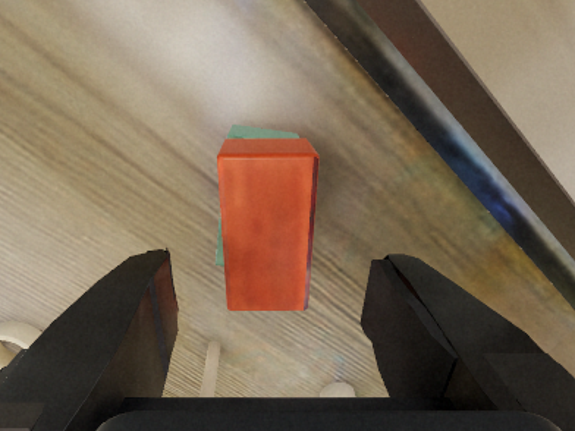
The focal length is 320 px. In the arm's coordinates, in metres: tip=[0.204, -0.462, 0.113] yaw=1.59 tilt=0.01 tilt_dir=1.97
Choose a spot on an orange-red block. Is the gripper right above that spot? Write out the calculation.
Orange-red block: at (283, 229)
Where the gripper would land: (268, 246)
Offset right in the picture ~ 0.005 m
Offset up in the picture ~ 0.006 m
Picture right, in the arm's axes = (cos(yaw), sin(yaw)) = (cos(1.59), sin(1.59)) = (-0.019, 1.000)
Picture up, in the arm's axes = (-sin(yaw), cos(yaw)) = (-1.000, -0.019)
Move = offset right * picture right + offset up * picture up = 0.005 * (-0.019, 1.000) + 0.006 * (-1.000, -0.019) = (-0.006, 0.005) m
Goal = tip + move = (0.204, -0.462) + (-0.006, 0.005) = (0.198, -0.457) m
Length of the move = sqrt((-0.006)**2 + 0.005**2) = 0.008 m
Lined up (within 0.02 m)? 0.008 < 0.02, so yes
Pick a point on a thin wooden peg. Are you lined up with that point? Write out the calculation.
Thin wooden peg: at (213, 361)
Where the gripper would land: (268, 246)
Offset right in the picture ~ -0.036 m
Offset up in the picture ~ -0.133 m
Picture right, in the arm's axes = (cos(yaw), sin(yaw)) = (cos(1.59), sin(1.59)) = (-0.019, 1.000)
Picture up, in the arm's axes = (-sin(yaw), cos(yaw)) = (-1.000, -0.019)
Move = offset right * picture right + offset up * picture up = -0.036 * (-0.019, 1.000) + (-0.133) * (-1.000, -0.019) = (0.134, -0.033) m
Goal = tip + move = (0.204, -0.462) + (0.134, -0.033) = (0.338, -0.495) m
Length of the move = sqrt(0.134**2 + (-0.033)**2) = 0.138 m
Lined up (within 0.02 m)? 0.138 >= 0.02, so no
